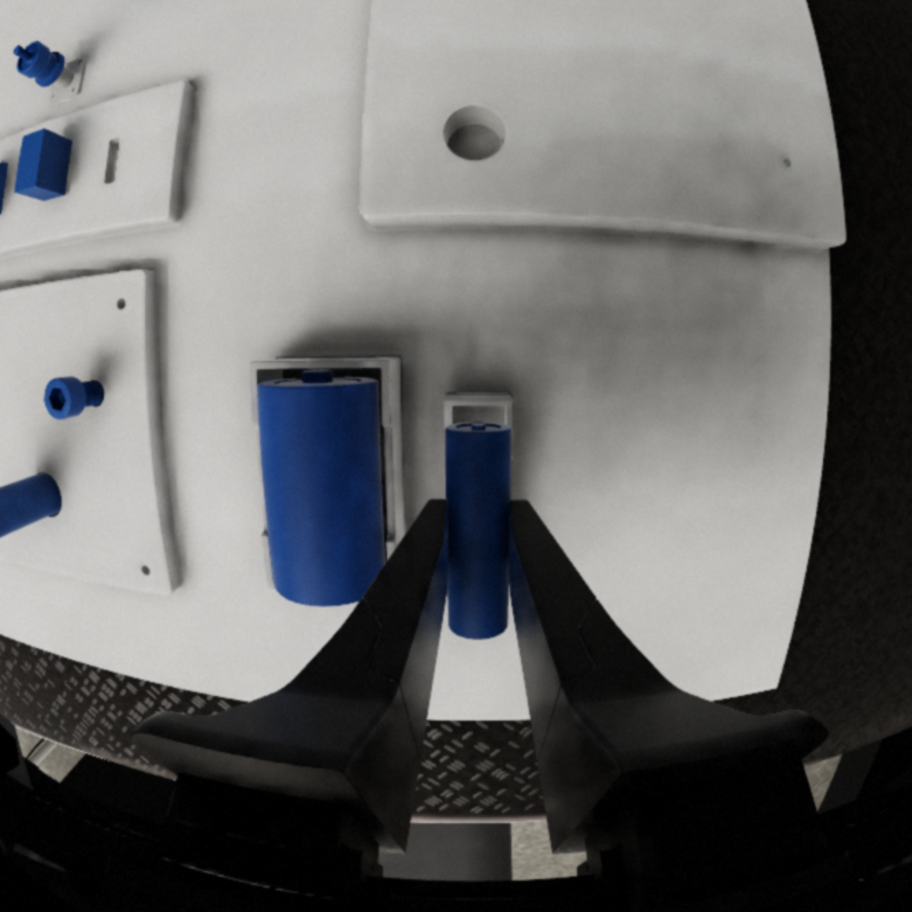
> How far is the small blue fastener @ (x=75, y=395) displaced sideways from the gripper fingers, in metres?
0.121 m to the left.
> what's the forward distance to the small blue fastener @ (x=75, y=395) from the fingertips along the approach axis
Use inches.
0.9 in.
